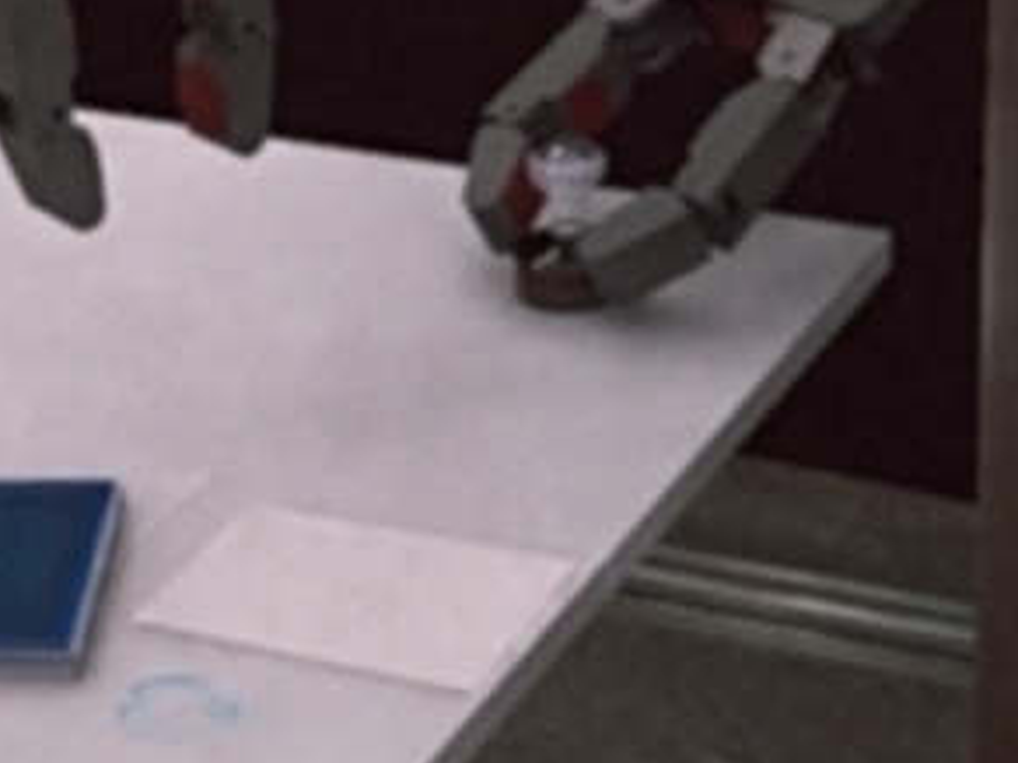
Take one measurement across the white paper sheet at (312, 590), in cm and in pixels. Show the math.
Actual size ≈ 14.5 cm
Edge pixels: (183, 567), (524, 628)
Size in the image = sqrt((524 - 183)^2 + (628 - 567)^2) = 346 px
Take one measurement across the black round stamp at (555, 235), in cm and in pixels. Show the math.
Actual size ≈ 6.9 cm
Edge pixels: (552, 293), (562, 140)
Size in the image = sqrt((562 - 552)^2 + (293 - 140)^2) = 153 px
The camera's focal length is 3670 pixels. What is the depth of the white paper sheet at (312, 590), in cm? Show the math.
Depth = focal length * actual size / size in the image = 3670 * 14.5 / 346 = 153.8 cm
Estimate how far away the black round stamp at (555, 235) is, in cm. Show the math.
Depth = focal length * actual size / size in the image = 3670 * 6.9 / 153 = 165.5 cm
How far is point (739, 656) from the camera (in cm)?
251.0
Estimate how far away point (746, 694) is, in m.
2.47
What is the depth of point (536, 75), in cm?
171.6
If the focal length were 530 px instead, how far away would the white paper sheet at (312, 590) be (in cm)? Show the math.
Depth = focal length * actual size / size in the image = 530 * 14.5 / 346 = 22.2 cm
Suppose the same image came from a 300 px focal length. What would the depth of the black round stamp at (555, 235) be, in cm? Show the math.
Depth = focal length * actual size / size in the image = 300 * 6.9 / 153 = 13.5 cm
